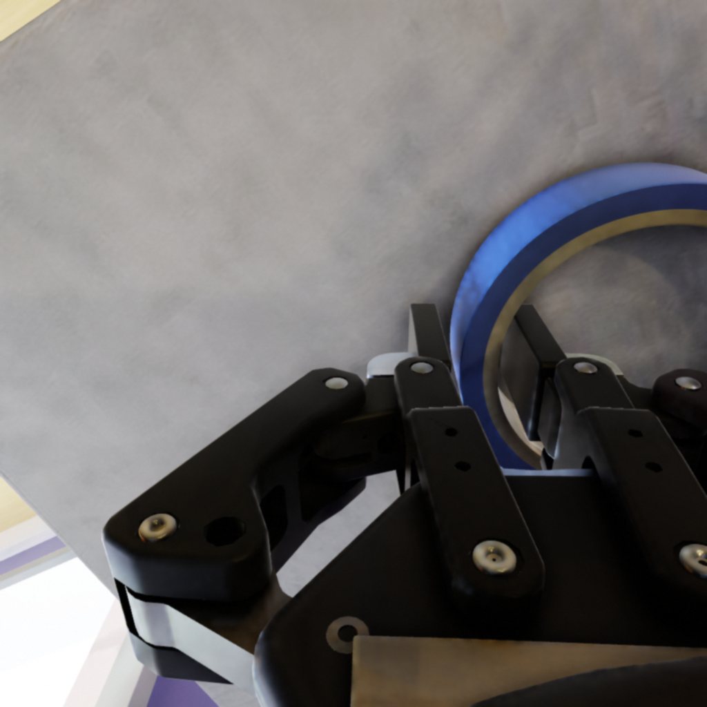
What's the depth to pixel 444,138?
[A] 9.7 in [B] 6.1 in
[B] 6.1 in
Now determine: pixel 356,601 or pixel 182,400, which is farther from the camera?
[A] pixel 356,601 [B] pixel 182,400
[B] pixel 182,400
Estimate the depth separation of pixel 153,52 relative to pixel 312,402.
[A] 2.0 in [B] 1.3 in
[B] 1.3 in
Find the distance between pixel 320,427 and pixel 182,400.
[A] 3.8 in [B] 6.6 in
[A] 3.8 in
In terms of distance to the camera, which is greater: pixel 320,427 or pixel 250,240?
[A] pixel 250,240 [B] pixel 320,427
[A] pixel 250,240
